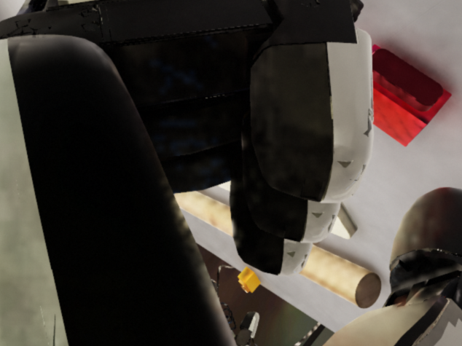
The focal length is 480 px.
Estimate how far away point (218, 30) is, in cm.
8.8
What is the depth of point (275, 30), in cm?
8.9
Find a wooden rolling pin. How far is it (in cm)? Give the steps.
Location: (361, 285)
Opposite edges: (334, 293), (350, 261)
Size in pixels = sqrt((350 - 334)^2 + (293 - 261)^2) = 36 px
Actual size: about 2.6 cm
Depth = focal length * actual size / size in pixels = 480 * 2.6 / 36 = 34.7 cm
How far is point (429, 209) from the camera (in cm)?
15.1
